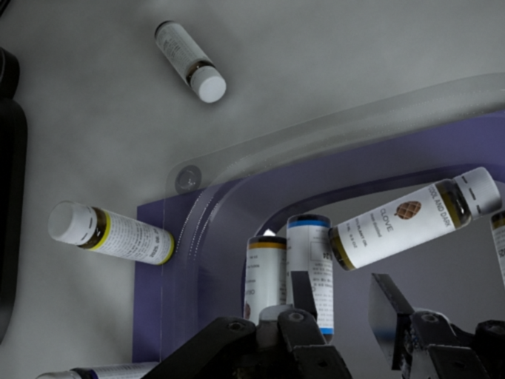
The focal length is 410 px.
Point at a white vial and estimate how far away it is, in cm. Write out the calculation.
Pixel: (170, 34)
Edge pixels: (170, 62), (194, 41)
Size in the image = √((194 - 170)² + (62 - 41)²) = 32 px
True size ≈ 2.3 cm
Distance from the camera = focal length × true size / size in the image = 410 × 2.3 / 32 = 29.5 cm
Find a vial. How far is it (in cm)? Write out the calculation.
Pixel: (393, 224)
Edge pixels: (334, 254), (464, 198)
Size in the image = √((464 - 334)² + (254 - 198)²) = 142 px
True size ≈ 6.3 cm
Distance from the camera = focal length × true size / size in the image = 410 × 6.3 / 142 = 18.2 cm
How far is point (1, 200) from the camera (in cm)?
35.4
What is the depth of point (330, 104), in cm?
25.4
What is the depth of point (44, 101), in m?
0.392
